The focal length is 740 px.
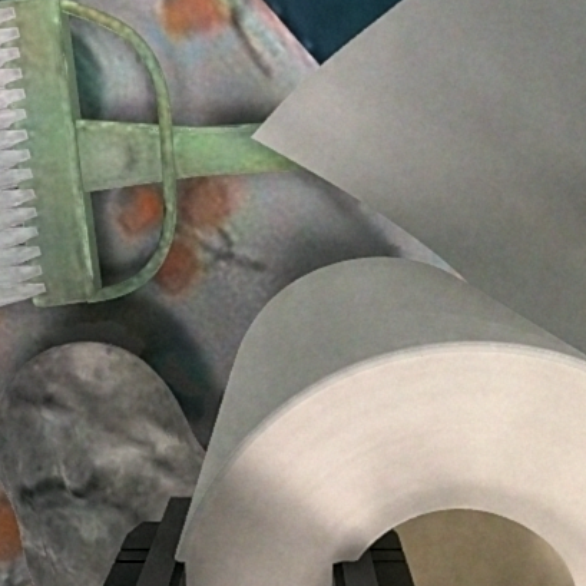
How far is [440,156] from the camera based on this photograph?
0.162 metres

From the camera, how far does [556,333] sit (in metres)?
0.183

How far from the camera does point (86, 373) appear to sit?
0.832ft

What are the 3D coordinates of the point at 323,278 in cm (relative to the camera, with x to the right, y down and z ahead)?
(0.8, -0.4, 20.8)

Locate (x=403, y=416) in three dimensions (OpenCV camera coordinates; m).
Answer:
(0.017, 0.019, 0.115)

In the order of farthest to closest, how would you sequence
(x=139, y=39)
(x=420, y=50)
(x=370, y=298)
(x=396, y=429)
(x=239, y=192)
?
(x=239, y=192) > (x=139, y=39) > (x=370, y=298) > (x=420, y=50) > (x=396, y=429)

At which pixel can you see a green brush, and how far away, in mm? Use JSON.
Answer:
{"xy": [30, 125], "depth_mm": 252}

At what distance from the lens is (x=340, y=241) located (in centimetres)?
27.5

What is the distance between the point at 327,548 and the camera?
11.8 centimetres

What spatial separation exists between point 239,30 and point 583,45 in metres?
0.173

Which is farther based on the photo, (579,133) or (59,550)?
(59,550)

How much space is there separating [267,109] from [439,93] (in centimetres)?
13.1

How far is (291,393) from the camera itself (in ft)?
0.384

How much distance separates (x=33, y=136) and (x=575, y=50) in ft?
0.631

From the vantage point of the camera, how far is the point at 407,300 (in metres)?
0.153

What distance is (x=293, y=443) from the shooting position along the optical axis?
0.381ft

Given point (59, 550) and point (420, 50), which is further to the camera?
point (59, 550)
